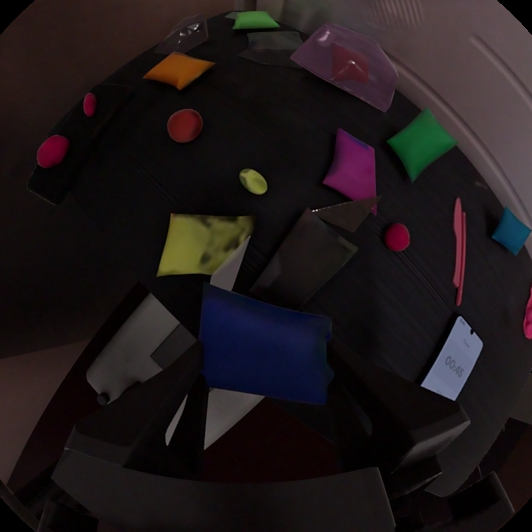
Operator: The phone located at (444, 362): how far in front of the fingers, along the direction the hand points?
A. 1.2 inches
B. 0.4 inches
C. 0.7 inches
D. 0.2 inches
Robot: A
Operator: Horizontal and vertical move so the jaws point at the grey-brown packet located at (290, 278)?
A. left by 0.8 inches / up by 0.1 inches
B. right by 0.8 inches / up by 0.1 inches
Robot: B
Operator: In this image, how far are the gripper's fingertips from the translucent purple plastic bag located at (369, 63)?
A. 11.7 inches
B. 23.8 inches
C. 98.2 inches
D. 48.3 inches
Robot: A
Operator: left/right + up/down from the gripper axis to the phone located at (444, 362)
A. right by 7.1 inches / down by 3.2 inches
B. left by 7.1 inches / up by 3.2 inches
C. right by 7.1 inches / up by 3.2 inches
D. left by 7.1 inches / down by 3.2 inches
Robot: A
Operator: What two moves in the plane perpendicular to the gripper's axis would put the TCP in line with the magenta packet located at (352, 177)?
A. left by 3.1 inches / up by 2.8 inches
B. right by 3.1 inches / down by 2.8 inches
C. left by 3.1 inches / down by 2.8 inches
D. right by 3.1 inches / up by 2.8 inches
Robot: D
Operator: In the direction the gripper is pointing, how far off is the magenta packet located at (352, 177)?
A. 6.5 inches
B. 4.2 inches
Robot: B
